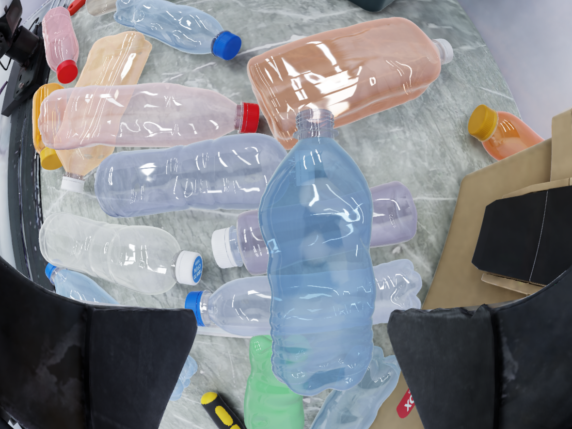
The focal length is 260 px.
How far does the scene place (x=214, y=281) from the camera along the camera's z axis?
0.250m

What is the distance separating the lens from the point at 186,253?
215mm

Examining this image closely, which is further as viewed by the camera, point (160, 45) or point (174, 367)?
point (160, 45)

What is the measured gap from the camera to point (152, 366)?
0.215 feet

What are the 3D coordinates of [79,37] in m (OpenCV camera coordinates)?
(-0.373, -0.313, 0.279)

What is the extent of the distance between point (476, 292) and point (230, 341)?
0.235m

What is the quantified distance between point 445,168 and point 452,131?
4.7 cm

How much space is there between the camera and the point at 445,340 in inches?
2.34

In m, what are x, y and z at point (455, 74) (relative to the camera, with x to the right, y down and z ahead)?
(0.214, -0.178, 0.244)

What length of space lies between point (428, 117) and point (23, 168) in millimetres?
602

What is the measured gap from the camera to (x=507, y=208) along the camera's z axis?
0.389 feet

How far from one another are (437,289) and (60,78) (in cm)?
54.6

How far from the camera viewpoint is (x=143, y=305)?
25.3cm

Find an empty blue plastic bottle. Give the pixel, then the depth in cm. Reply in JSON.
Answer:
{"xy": [145, 15], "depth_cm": 21.5}

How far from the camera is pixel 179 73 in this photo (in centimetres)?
26.1

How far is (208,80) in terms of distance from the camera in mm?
258

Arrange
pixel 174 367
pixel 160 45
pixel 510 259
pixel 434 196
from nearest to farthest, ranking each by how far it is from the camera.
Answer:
pixel 174 367, pixel 510 259, pixel 434 196, pixel 160 45

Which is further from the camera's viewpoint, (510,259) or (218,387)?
(218,387)
